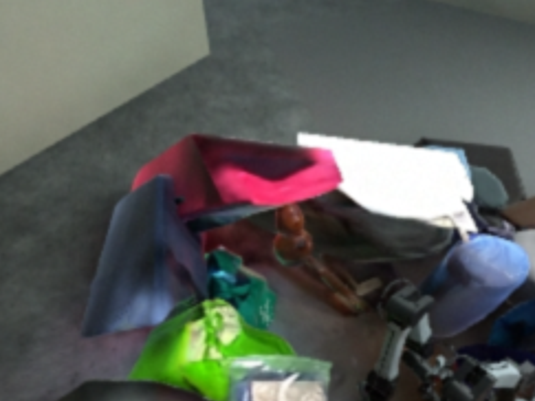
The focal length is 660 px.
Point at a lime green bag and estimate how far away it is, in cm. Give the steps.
Location: (183, 358)
Edges: (198, 394), (238, 313)
Apparent span = sqrt((238 - 198)^2 + (394 - 313)^2) = 90 px
Real span: about 27.9 cm
Distance = focal length * real span / apparent span = 660 * 27.9 / 90 = 204.6 cm
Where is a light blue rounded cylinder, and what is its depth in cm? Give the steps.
Location: (474, 296)
Edges: (454, 244), (488, 312)
Apparent span = sqrt((488 - 454)^2 + (312 - 244)^2) = 76 px
Real span: about 25.9 cm
Distance = focal length * real span / apparent span = 660 * 25.9 / 76 = 224.9 cm
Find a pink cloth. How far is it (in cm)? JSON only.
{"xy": [221, 175], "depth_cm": 221.2}
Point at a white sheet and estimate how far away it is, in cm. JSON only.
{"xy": [419, 199], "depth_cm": 220.1}
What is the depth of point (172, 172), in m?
2.523
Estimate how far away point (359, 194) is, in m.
2.225
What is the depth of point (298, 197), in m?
2.111
